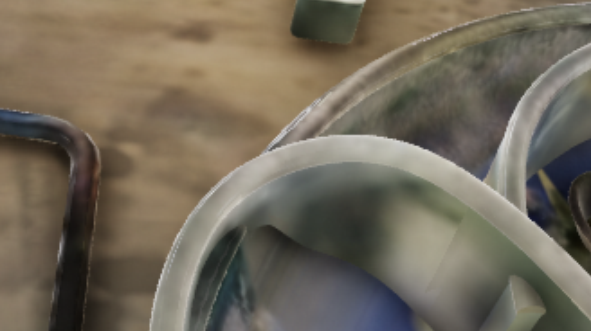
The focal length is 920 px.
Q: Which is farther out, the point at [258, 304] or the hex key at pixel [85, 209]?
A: The hex key at pixel [85, 209].
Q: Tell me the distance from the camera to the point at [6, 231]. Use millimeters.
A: About 214 millimeters.
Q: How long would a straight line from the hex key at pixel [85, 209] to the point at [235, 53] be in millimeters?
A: About 73 millimeters.
